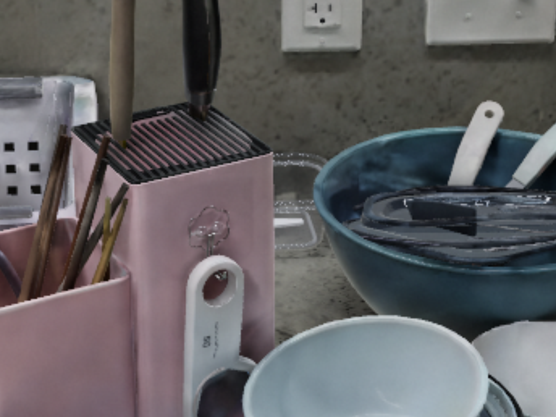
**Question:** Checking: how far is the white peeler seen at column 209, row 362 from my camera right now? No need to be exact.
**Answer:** ~87 cm

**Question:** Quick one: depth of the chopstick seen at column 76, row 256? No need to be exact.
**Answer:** ~83 cm

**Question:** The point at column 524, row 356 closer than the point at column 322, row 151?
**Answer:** yes

